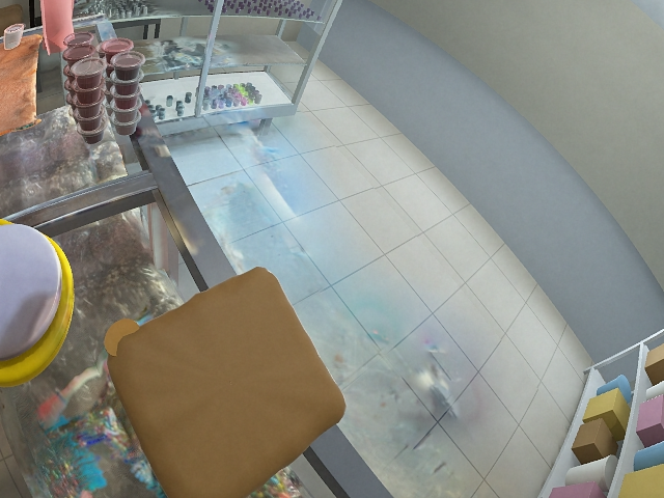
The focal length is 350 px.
dist the stacked capped red cups at pixel 119,110 to the lidded cup at pixel 90,93?

5.5 cm

In this photo, does the lidded cup at pixel 90,93 lie less than 18 cm from the point the shot was taken from? (yes/no)

No

Is the stacked capped red cups at pixel 119,110 out past 20 cm from the camera? (yes/no)

Yes

